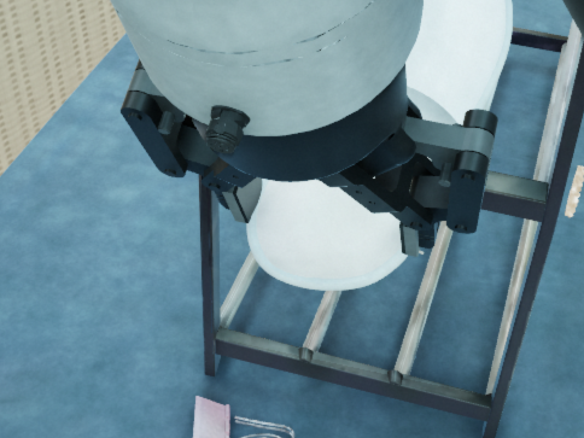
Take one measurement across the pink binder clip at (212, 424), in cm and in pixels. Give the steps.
Physical size: about 2.1 cm
Edge pixels: (194, 424), (228, 424)
Apparent size = 228 - 194 = 34 px
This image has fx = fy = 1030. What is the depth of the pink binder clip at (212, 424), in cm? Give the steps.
Distance from the camera = focal length * physical size / apparent size = 1030 * 2.1 / 34 = 63.6 cm
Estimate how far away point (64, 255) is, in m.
0.728
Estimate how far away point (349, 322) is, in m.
0.690
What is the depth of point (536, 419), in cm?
63.5
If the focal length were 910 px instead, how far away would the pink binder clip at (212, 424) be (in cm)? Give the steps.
Distance from the camera = focal length * physical size / apparent size = 910 * 2.1 / 34 = 56.2 cm
